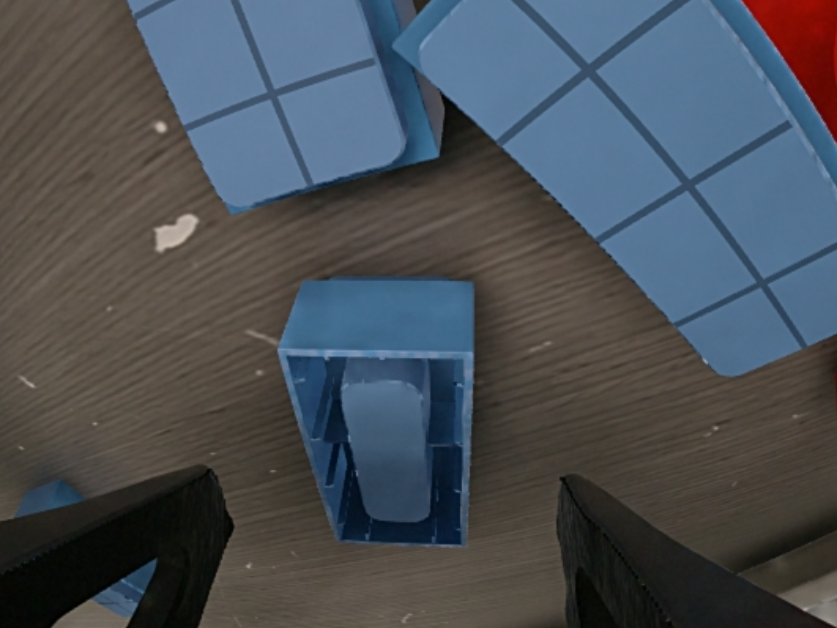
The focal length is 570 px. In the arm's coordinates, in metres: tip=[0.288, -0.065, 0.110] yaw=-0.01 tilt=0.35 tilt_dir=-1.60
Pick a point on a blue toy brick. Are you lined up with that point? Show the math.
Blue toy brick: pixel (355, 374)
Going straight down, the gripper lands at: (391, 449)
Error right in the picture ≈ -0.005 m
Error up in the picture ≈ 0.018 m
Picture right, in the arm's axes = (cos(yaw), sin(yaw)) = (cos(-0.01), sin(-0.01)) = (1.000, -0.010)
Picture up, in the arm's axes = (-sin(yaw), cos(yaw)) = (0.010, 1.000)
Move = error right × picture right + error up × picture up = -0.005 × (1.000, -0.010) + 0.018 × (0.010, 1.000) = (-0.005, 0.018) m
Goal = tip + move = (0.288, -0.065) + (-0.005, 0.018) = (0.283, -0.047) m
Distance to move = √((-0.005)² + 0.018²) = 0.019 m
Lined up (within 0.02 m)? 0.019 < 0.02, so yes
